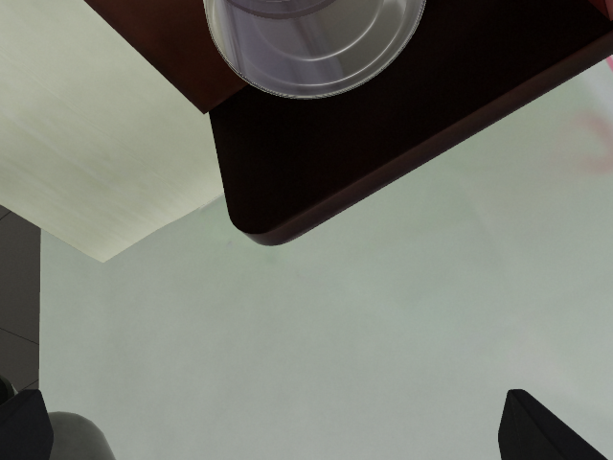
**Identify whether pixel (166, 22) is left or right of the gripper in the image.**
left

**Does pixel (519, 84) lie left or right of the jaws?**
right

**how far do the fingers have to go forward to get to pixel (519, 84)
Measure in mm.**
approximately 144 millimetres

**How far does pixel (53, 457) sit from the gripper fingertips (mm)?**
approximately 297 millimetres

